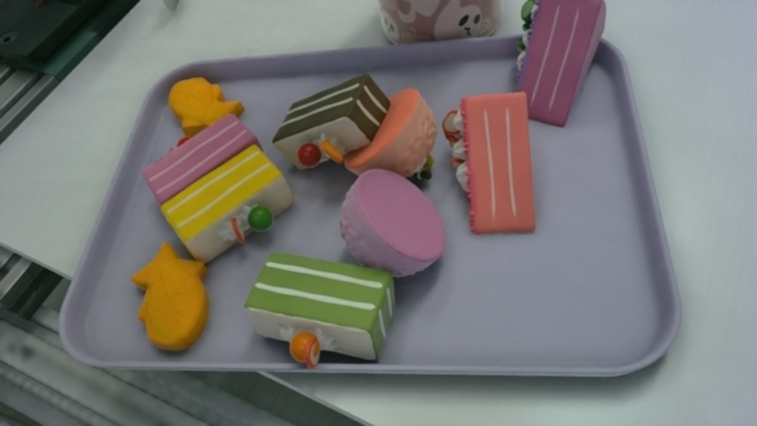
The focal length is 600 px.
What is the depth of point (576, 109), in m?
0.361
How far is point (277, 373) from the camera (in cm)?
30.0
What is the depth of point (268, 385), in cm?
110.3
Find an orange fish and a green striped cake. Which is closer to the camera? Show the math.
Orange fish: at (177, 308), depth: about 31.2 cm
Green striped cake: at (322, 317), depth: about 27.5 cm
Comparison: 27.5 < 31.2
Answer: green striped cake
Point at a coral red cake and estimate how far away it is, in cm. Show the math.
Location: (500, 188)
Edges: (483, 94), (493, 232)
Apparent span = sqrt((493 - 483)^2 + (232 - 94)^2) = 138 px
True span: about 7.3 cm
Distance = focal length * true span / apparent span = 600 * 7.3 / 138 = 31.7 cm
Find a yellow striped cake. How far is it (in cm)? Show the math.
Location: (240, 193)
Edges: (180, 238), (281, 173)
Apparent span = sqrt((281 - 180)^2 + (238 - 173)^2) = 120 px
True span: about 6.4 cm
Distance = focal length * true span / apparent span = 600 * 6.4 / 120 = 32.0 cm
